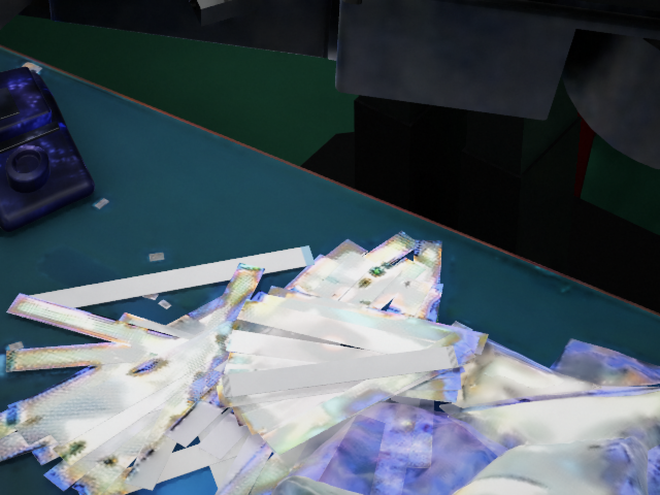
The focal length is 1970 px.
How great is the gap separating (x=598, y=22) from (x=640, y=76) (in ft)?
0.128

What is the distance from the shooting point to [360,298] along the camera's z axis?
3.224 ft

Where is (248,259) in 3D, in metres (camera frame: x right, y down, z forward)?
(-0.042, 0.006, 1.005)

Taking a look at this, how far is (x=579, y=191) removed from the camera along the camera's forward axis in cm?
198.7

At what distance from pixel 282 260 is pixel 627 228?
882 millimetres

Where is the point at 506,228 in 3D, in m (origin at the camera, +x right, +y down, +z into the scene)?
(0.127, -0.014, 1.408)

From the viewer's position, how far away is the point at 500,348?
95.8 centimetres

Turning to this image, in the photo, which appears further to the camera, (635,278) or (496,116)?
(635,278)

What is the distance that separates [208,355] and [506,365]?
145mm

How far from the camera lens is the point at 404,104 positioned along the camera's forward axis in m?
1.402

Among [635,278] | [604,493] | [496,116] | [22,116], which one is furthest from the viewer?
[635,278]

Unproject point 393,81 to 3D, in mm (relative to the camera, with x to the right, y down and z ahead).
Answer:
(22, -58, 686)

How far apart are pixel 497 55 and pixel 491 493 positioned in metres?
0.286

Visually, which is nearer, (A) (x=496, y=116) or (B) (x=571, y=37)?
(B) (x=571, y=37)

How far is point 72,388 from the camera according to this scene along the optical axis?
944 millimetres

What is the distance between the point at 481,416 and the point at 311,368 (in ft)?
0.273

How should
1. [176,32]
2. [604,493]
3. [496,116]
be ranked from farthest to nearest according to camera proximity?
[496,116], [604,493], [176,32]

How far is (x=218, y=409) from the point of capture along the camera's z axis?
932mm

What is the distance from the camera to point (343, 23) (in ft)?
2.127

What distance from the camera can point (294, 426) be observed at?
91.1 cm

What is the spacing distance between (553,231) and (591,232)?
375mm

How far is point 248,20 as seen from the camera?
2.246 feet

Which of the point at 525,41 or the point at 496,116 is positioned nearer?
the point at 525,41
